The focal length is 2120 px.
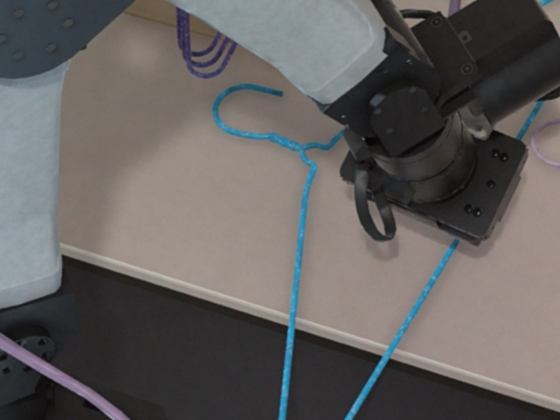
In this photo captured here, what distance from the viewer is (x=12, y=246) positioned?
1118 millimetres

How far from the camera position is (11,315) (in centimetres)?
115.0

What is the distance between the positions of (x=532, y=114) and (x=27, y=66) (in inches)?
22.06

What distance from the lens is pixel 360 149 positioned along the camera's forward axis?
1.203m

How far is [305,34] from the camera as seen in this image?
3.547 feet

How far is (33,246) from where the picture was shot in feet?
3.692

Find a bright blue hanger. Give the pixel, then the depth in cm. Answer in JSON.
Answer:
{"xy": [296, 275], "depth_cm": 139.5}

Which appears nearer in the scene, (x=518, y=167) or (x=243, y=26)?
(x=243, y=26)

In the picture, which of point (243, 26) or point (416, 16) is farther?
point (416, 16)

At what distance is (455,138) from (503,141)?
0.078 metres

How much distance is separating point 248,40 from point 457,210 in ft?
0.879

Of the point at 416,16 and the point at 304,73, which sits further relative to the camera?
the point at 416,16

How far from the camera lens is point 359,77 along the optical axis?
1116 mm

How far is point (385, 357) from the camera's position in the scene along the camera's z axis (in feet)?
4.446

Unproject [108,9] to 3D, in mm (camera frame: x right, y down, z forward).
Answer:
(-79, -92, 975)

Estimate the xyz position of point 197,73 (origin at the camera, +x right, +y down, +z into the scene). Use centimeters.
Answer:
(-5.4, -9.0, 138.8)

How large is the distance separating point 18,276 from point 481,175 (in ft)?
1.025

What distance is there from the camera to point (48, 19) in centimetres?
96.3
